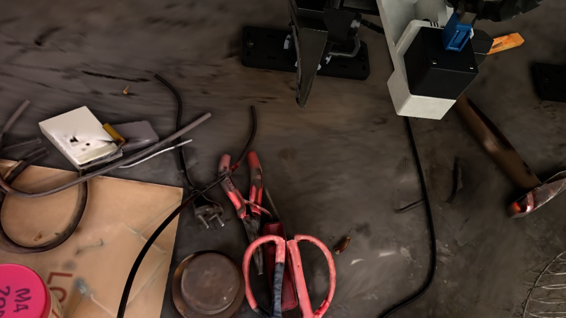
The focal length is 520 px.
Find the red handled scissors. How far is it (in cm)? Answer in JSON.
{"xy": [304, 312], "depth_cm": 60.1}
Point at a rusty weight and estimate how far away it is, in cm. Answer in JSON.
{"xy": [221, 278], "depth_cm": 56.2}
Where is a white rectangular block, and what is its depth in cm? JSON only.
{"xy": [84, 148], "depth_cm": 64.0}
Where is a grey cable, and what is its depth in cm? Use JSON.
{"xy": [204, 116], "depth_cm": 71.1}
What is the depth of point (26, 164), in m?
0.631
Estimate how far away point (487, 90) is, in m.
0.859
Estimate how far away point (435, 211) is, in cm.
73.7
